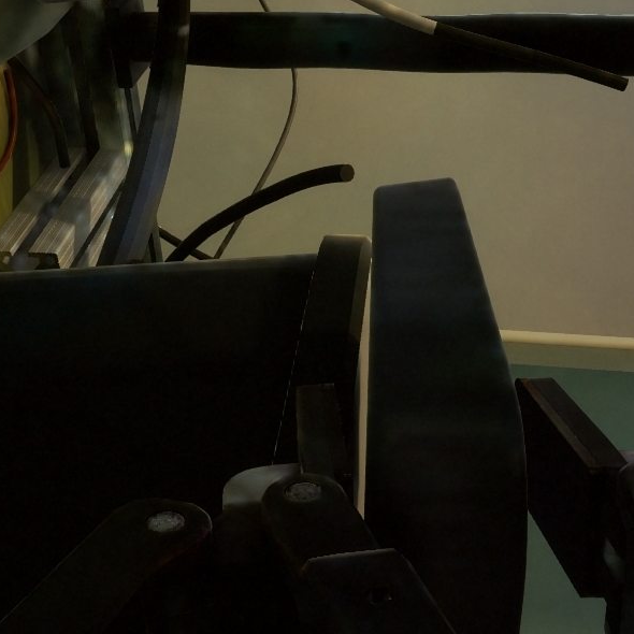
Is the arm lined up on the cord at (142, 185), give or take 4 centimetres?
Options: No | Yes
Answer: No
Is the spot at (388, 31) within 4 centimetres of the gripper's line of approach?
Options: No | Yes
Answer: No
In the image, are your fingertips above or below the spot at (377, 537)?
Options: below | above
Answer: above
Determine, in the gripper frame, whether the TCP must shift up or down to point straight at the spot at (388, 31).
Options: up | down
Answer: up
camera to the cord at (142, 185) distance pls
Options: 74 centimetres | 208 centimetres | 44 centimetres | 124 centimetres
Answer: 44 centimetres
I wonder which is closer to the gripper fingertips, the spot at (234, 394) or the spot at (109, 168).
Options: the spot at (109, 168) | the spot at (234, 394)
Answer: the spot at (234, 394)
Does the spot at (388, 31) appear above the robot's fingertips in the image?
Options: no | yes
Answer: yes
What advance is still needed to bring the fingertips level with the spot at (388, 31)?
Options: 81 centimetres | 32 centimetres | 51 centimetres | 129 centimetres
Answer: 32 centimetres
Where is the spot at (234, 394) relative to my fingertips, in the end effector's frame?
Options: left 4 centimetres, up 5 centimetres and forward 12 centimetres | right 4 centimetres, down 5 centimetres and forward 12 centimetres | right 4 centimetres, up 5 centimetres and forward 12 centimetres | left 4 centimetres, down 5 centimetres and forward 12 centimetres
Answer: left 4 centimetres, down 5 centimetres and forward 12 centimetres
